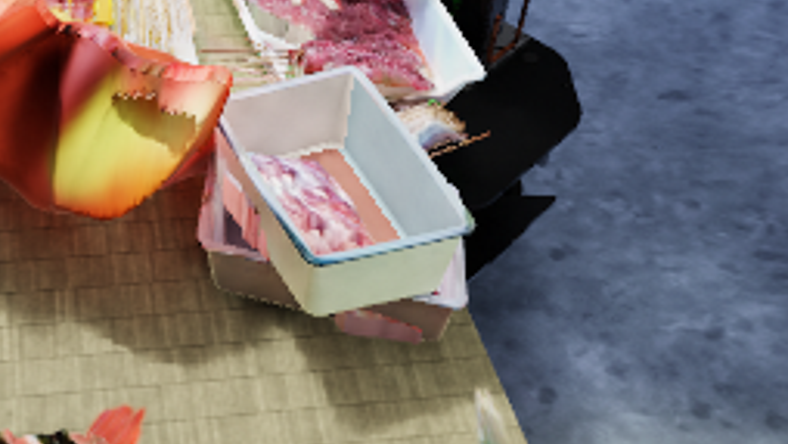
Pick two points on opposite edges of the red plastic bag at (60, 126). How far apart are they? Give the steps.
Real span ≈ 19.9 cm
Edge pixels: (28, 201), (103, 28)
Apparent span = √((103 - 28)² + (201 - 28)²) = 189 px
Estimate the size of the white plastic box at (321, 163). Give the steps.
Real span ≈ 26.6 cm
Edge pixels: (267, 84), (409, 294)
Apparent span = √((409 - 267)² + (294 - 84)²) = 254 px
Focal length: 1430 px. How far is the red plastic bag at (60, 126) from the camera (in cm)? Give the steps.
Distance from the camera = focal length × real span / apparent span = 1430 × 19.9 / 189 = 150.6 cm
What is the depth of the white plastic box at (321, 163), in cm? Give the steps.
Distance from the camera = focal length × real span / apparent span = 1430 × 26.6 / 254 = 149.8 cm
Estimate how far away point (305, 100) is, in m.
1.520
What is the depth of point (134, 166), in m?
1.367
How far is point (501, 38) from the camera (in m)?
2.518
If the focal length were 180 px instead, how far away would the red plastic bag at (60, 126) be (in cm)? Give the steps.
Distance from the camera = focal length × real span / apparent span = 180 × 19.9 / 189 = 19.0 cm
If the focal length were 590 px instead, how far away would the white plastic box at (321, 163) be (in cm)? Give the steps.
Distance from the camera = focal length × real span / apparent span = 590 × 26.6 / 254 = 61.8 cm
